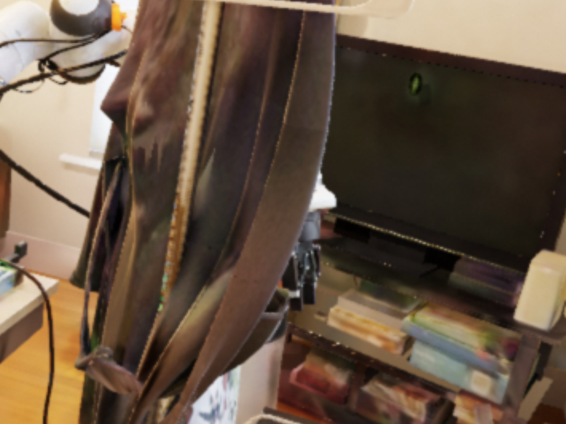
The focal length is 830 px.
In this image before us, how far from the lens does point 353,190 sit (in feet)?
9.432

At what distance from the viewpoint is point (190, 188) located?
96.0 centimetres

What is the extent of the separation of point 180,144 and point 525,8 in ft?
7.107

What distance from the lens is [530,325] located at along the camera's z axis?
8.204 feet

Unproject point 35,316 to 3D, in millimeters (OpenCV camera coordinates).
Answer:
(-519, 220, 1704)

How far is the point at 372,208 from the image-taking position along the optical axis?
2848 millimetres

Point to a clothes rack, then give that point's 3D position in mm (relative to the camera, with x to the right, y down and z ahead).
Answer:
(188,163), at (-108, -56, 950)

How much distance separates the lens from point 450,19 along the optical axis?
2936mm

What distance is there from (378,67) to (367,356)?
0.942m

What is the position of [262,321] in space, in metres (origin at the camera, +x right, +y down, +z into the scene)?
(-0.026, 0.134, 1.015)

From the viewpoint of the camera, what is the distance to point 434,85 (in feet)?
8.720

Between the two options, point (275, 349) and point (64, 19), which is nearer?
point (64, 19)

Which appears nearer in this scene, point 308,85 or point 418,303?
point 308,85

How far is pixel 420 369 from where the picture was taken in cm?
269.5

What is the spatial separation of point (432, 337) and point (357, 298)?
339 mm

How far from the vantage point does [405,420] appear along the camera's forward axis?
2.738 m

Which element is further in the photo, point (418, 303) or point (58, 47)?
point (418, 303)

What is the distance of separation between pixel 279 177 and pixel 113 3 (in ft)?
2.405
